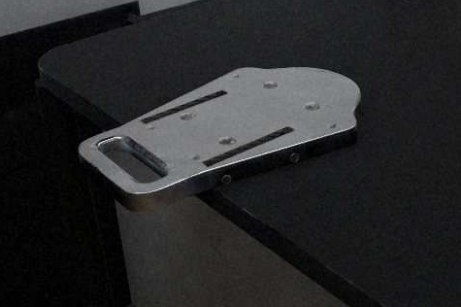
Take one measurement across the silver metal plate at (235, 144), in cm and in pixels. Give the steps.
Physical size ≈ 28.6 cm
Edges: (87, 175), (357, 86)
Apparent size = √((357 - 87)² + (175 - 86)²) = 284 px
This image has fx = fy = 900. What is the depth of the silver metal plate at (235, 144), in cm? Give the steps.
Depth = focal length × physical size / apparent size = 900 × 28.6 / 284 = 90.6 cm
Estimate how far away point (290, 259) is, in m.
0.728
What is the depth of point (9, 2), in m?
1.500
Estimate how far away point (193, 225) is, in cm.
150.3
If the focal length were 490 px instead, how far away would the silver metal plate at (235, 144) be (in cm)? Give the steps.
Depth = focal length × physical size / apparent size = 490 × 28.6 / 284 = 49.3 cm
